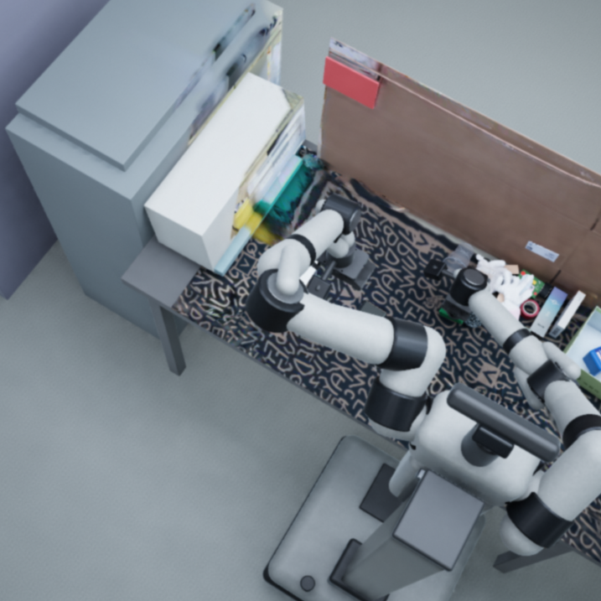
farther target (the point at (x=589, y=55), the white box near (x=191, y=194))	point at (x=589, y=55)
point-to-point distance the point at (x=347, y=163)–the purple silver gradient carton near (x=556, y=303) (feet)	2
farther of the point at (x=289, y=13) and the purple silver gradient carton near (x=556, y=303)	point at (x=289, y=13)
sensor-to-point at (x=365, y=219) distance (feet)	7
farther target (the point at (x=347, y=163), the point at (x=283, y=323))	point at (x=347, y=163)
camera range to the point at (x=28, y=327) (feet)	9
